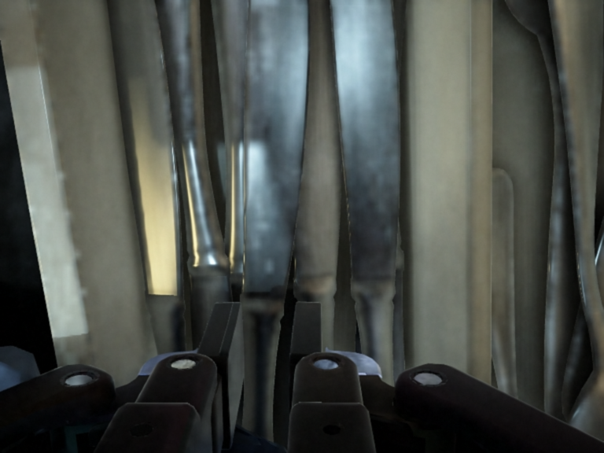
From the lens, the surface at 273,17 is about 0.15 m away.
Measured from the camera, the knife near 362,67 is 0.16 m away.
The scene depth at the surface at 145,361 is 0.17 m.
The scene depth at the surface at 147,177 is 0.16 m.
From the viewpoint of this photo, the surface at 107,89 is 0.15 m away.
Along the camera's viewing axis, the surface at 573,74 is 0.15 m out.
The distance from the camera to the surface at 421,267 comes out to 0.17 m.
As the crow flies, the surface at 421,267 to the knife near 362,67 is 0.06 m.
